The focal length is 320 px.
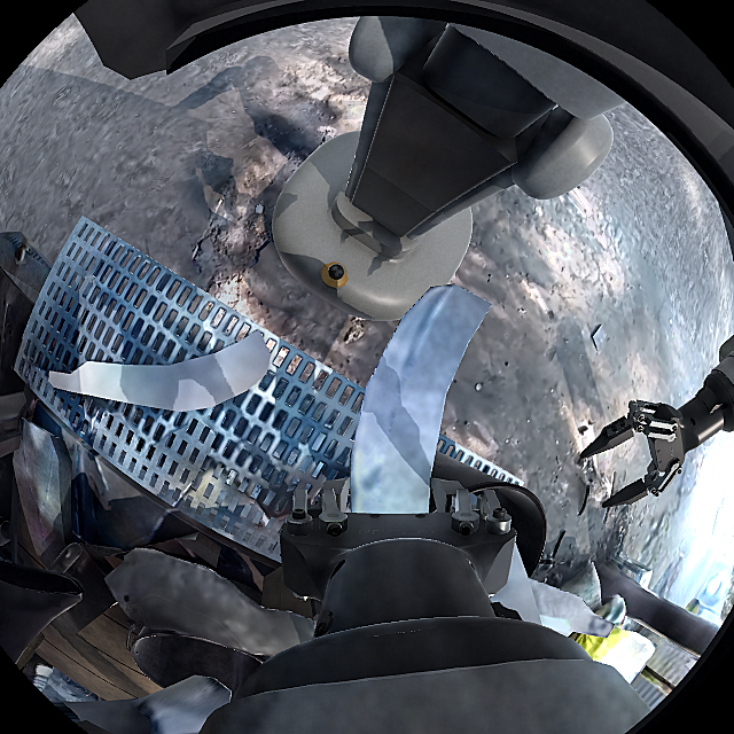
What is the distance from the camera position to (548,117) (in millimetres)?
241

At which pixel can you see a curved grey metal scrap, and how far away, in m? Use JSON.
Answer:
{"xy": [218, 606], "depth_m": 0.271}

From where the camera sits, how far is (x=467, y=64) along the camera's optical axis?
0.556ft

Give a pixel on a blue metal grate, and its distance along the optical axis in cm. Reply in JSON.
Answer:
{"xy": [127, 467], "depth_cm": 35.1}

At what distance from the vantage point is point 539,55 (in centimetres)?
11.0

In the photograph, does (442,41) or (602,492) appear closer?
(442,41)

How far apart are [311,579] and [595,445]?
289 millimetres

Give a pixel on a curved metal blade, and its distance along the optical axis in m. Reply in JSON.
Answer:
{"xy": [391, 412], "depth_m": 0.224}

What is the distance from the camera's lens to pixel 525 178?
259mm

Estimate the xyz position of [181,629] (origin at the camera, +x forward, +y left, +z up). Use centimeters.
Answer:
(23.0, 21.2, -30.0)

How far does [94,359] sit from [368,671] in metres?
0.501

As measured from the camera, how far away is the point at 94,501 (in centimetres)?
33.7

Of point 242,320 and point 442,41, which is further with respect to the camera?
point 242,320

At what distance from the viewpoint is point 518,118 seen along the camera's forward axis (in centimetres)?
20.2

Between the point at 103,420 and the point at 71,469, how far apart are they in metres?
0.123

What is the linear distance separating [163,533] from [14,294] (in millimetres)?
713

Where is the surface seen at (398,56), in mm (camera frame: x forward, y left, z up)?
(196, -30, 292)

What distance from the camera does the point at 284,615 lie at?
0.900 feet

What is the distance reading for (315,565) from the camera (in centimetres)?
9.1

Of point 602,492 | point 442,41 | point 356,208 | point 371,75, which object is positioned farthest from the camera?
point 602,492
